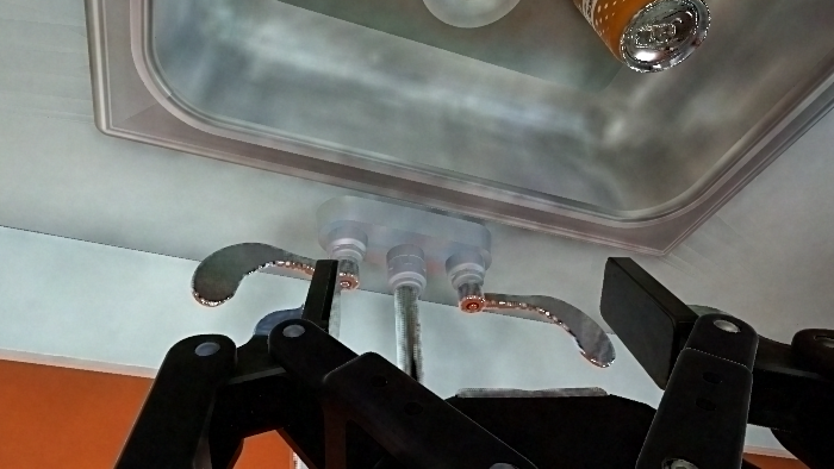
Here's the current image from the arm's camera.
Which direction and how far sideways to align the fingertips with the faucet spout?
left: 1.0 centimetres
Which is nearer the gripper, the orange drink can or the faucet handle at (226, 273)?
the faucet handle
What lateral offset separates point (104, 207) from the gripper's fingertips?
left: 24.7 centimetres
